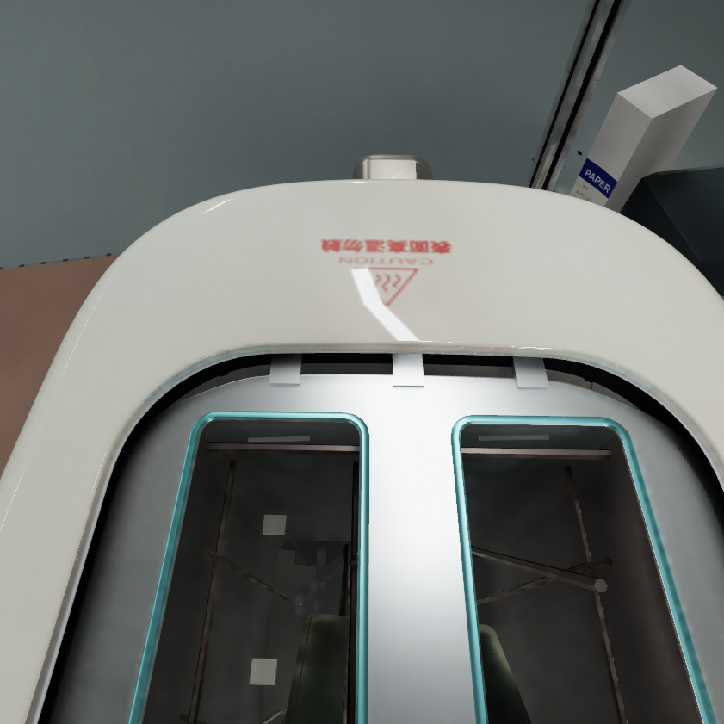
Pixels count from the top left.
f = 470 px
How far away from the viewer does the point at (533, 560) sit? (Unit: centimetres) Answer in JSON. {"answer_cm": 12.4}
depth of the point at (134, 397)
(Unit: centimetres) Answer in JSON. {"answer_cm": 7.3}
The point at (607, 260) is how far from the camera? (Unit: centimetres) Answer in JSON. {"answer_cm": 8.9}
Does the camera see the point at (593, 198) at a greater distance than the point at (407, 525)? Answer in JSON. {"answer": true}
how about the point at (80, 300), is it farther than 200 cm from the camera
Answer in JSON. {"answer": false}
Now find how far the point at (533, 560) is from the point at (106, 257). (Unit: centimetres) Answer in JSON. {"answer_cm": 95.4}
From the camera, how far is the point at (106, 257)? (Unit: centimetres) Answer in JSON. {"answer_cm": 88.1}
